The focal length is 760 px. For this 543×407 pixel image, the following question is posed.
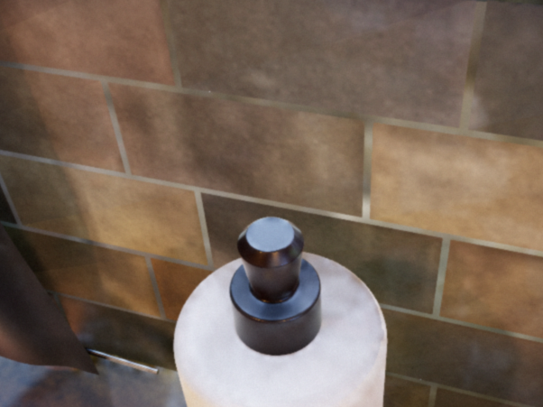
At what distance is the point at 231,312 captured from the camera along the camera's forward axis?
217 mm

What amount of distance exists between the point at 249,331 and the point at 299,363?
0.053ft

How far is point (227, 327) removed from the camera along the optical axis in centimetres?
21.3

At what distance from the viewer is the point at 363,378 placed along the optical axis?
0.664 feet

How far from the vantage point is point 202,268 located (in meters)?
0.339

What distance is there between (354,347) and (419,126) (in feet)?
0.260

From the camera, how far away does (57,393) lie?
1.339 ft

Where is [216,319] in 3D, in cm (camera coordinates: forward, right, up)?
(21.6, -1.5, -3.3)

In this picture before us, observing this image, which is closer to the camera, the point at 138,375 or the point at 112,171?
the point at 112,171

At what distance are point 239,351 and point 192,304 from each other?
0.023 metres

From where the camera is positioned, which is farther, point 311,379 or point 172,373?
point 172,373

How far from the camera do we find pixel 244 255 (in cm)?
18.8

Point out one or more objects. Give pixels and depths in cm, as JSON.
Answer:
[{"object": "thin metal rod", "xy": [101, 354], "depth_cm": 41.3}]

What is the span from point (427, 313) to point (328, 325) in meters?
0.111

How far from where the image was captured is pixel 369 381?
0.204 m

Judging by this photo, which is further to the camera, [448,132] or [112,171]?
[112,171]

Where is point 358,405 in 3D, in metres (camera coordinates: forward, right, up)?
(0.204, 0.023, -0.054)

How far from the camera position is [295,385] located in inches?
7.86
